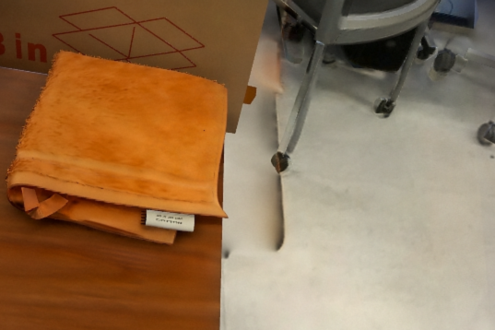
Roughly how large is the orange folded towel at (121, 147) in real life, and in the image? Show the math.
Real size: about 16.9 cm
Opposite edges: (23, 128), (219, 166)
Size in pixels = sqrt((219 - 23)^2 + (166 - 128)^2) = 200 px
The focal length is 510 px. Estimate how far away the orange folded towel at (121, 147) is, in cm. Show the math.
Distance = focal length * real size / size in pixels = 510 * 16.9 / 200 = 43.1 cm
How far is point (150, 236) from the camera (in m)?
0.419
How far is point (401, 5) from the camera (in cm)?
127.8
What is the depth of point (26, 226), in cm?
41.2
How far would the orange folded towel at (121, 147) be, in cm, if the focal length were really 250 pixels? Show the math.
Distance = focal length * real size / size in pixels = 250 * 16.9 / 200 = 21.1 cm
